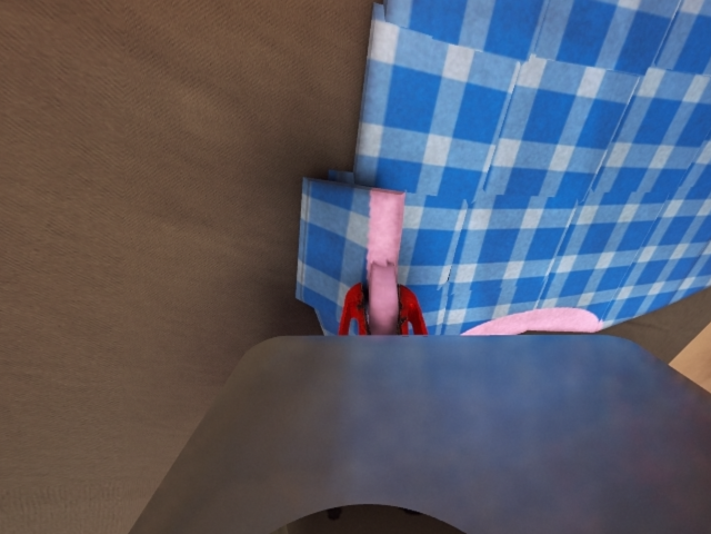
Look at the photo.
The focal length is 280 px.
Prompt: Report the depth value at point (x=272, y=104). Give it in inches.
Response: About 5 in

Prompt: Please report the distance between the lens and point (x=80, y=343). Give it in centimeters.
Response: About 17 cm

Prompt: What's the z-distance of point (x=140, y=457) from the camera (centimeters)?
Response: About 22 cm

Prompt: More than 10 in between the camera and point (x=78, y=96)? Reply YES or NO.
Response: NO

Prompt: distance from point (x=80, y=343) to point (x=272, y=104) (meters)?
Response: About 0.17 m

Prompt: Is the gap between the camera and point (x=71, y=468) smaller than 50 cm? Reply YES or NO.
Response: YES

